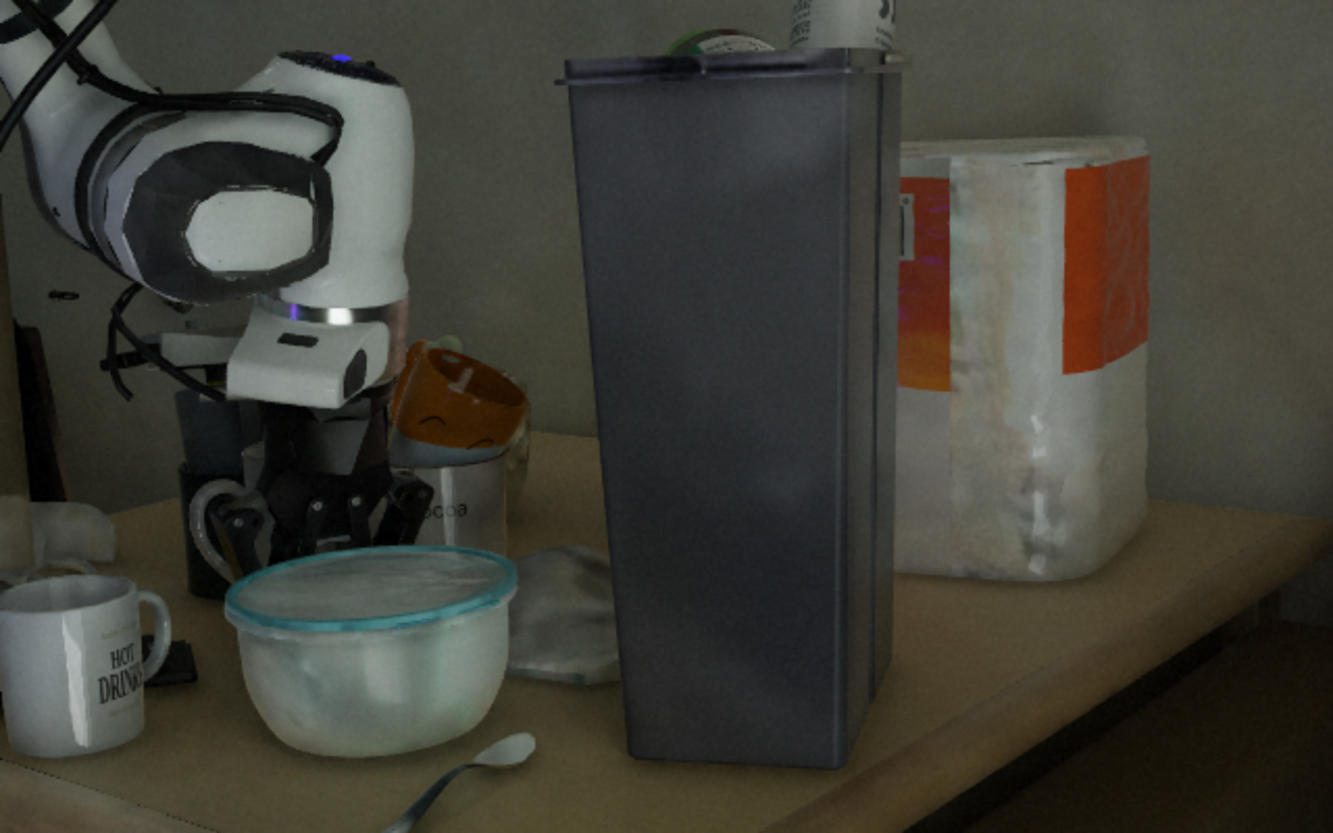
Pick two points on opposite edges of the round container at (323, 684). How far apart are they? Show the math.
Actual size: about 13.7 cm
Edges: (246, 685), (505, 666)
Size in the image = sqrt((505 - 246)^2 + (685 - 666)^2) = 260 px
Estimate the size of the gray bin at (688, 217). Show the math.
Actual size: about 35.4 cm
Edges: (733, 52), (733, 764)
Size in the image = 764 - 52 = 712 px
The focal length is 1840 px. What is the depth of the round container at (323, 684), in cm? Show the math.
Distance from the camera = focal length * actual size / size in the image = 1840 * 13.7 / 260 = 97.0 cm
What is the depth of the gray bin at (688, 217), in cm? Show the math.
Distance from the camera = focal length * actual size / size in the image = 1840 * 35.4 / 712 = 91.5 cm
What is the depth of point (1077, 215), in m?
1.212
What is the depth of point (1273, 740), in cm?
112.6
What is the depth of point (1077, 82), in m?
1.493
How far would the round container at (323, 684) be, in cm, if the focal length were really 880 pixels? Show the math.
Distance from the camera = focal length * actual size / size in the image = 880 * 13.7 / 260 = 46.4 cm
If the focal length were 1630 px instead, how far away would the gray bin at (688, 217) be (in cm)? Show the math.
Distance from the camera = focal length * actual size / size in the image = 1630 * 35.4 / 712 = 81.0 cm
